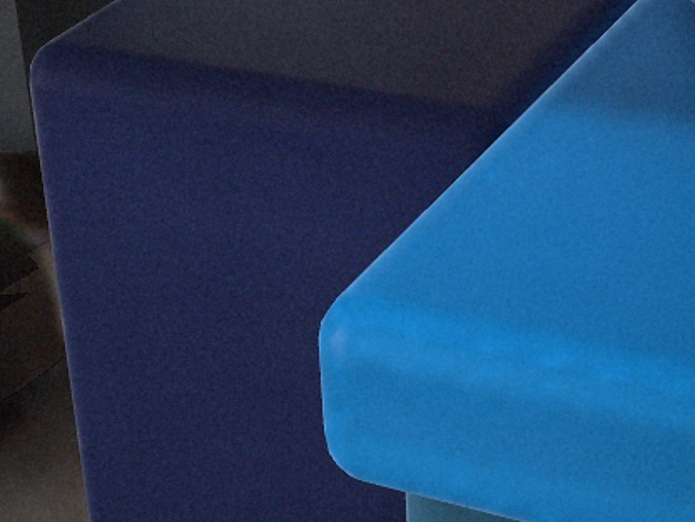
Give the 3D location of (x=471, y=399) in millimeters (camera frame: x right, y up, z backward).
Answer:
(26, -29, -398)

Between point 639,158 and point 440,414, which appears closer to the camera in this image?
point 440,414

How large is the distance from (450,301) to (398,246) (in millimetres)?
29

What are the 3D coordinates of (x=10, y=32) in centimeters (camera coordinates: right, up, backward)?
(-21.5, 14.6, -122.7)

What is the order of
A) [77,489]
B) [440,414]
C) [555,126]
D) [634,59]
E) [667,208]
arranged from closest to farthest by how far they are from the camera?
1. [440,414]
2. [667,208]
3. [555,126]
4. [634,59]
5. [77,489]

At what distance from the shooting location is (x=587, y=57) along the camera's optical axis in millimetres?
524

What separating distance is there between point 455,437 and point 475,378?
0.052 ft

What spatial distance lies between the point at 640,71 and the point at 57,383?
19.17 inches

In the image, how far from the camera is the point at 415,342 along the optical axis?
0.402 meters

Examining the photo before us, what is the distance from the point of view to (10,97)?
1.252 metres

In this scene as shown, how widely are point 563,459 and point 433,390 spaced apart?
0.031m

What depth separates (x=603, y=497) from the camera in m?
0.393

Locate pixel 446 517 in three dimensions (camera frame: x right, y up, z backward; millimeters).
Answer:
(24, -61, -458)

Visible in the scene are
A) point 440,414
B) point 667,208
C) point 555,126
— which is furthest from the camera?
point 555,126

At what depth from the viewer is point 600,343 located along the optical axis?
0.390m

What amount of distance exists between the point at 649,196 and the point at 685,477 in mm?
87

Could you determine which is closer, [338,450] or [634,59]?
[338,450]

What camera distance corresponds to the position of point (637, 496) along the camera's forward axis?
38.9 cm

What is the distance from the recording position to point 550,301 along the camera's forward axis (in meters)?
0.405

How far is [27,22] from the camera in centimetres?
123.0

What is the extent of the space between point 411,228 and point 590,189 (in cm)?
4.4

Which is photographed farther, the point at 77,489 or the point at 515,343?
the point at 77,489

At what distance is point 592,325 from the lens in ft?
1.298
